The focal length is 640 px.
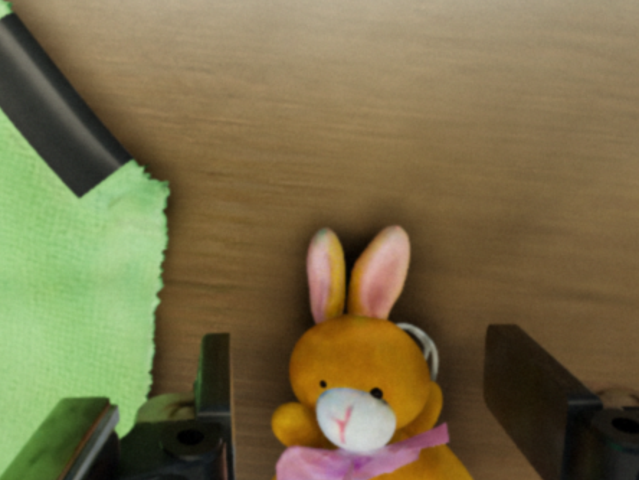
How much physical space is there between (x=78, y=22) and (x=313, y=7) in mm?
63

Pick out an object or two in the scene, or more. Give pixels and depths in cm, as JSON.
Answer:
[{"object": "orange plush", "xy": [359, 451], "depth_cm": 16.7}]

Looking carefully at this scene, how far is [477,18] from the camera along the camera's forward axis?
17.7cm

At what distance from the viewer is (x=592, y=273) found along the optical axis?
0.20 meters

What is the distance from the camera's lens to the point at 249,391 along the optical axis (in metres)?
0.19

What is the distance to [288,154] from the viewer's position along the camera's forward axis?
0.585 feet

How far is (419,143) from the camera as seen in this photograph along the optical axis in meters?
0.18

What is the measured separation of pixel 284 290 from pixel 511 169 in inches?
2.86

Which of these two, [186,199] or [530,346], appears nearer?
[530,346]

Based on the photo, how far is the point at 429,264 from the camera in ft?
0.63

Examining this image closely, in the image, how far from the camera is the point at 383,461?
6.66 inches

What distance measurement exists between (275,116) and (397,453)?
0.09m

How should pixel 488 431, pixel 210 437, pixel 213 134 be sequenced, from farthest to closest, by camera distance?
pixel 488 431, pixel 213 134, pixel 210 437

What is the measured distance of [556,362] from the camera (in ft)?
0.48

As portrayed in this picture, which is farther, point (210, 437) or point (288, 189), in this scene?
point (288, 189)

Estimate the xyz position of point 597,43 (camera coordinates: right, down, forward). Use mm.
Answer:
(75, -53, 183)

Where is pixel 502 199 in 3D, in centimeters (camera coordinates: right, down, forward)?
(5.1, -1.2, 19.0)

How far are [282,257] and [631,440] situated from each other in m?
0.10
